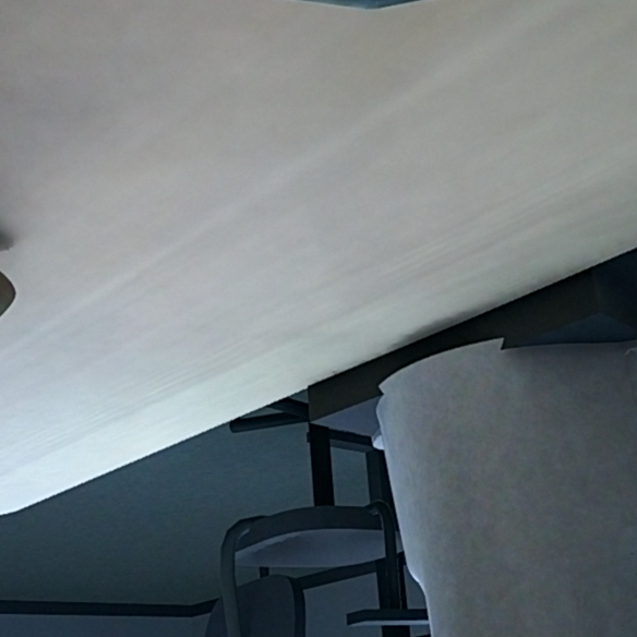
**Question:** whether the point at (x=516, y=427) is farther from the viewer than the point at (x=169, y=19)
**Answer:** Yep

**Question:** I want to know how far the point at (x=17, y=84) is from the point at (x=259, y=92).
**Answer:** 6.5 centimeters

**Question:** Could you tell me how far apart the point at (x=516, y=427) and the point at (x=169, y=19) really are?
**Answer:** 24.4 centimeters

**Question:** quick q: the point at (x=144, y=290) under 20 centimeters from the cam?
**Answer:** Nope

**Question:** How far is the point at (x=259, y=92) from me, looking through this camera?
**Answer:** 27.2 centimeters

